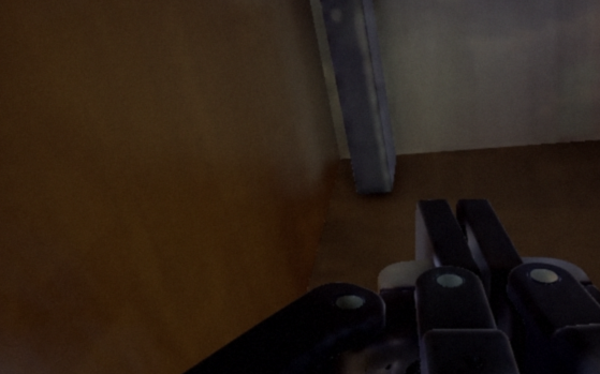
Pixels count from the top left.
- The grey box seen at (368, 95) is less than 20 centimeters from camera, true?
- No.
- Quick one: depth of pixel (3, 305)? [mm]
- Around 148 millimeters.
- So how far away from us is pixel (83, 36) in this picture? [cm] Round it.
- Around 18 centimeters.
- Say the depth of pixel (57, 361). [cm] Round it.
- Around 16 centimeters.
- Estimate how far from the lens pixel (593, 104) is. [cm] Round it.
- Around 43 centimeters.
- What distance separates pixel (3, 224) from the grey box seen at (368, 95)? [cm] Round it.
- Around 28 centimeters.
